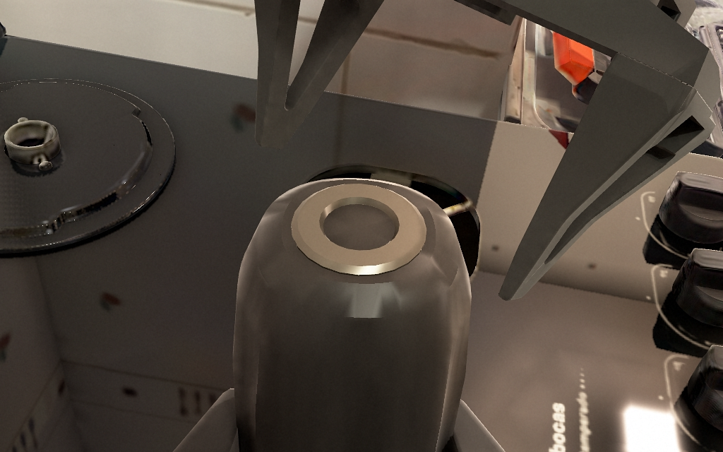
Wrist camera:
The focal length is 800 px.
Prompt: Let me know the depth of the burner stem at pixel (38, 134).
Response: about 47.4cm

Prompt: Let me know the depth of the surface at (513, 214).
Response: about 47.6cm

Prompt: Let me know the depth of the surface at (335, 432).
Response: about 8.0cm

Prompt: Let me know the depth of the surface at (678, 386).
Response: about 38.9cm

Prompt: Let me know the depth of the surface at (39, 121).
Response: about 46.9cm

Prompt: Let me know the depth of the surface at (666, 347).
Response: about 40.8cm

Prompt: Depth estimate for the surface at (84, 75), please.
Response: about 54.4cm

